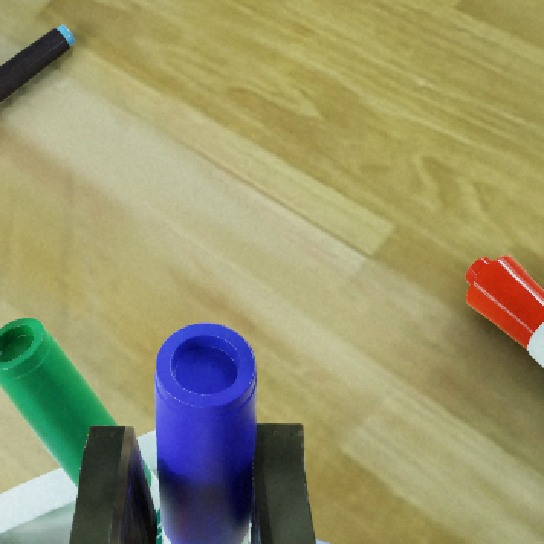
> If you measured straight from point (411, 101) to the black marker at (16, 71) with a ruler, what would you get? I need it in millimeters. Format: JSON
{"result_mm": 144}
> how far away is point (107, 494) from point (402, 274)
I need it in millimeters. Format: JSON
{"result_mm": 228}
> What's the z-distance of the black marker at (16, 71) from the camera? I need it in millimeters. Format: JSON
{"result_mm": 443}
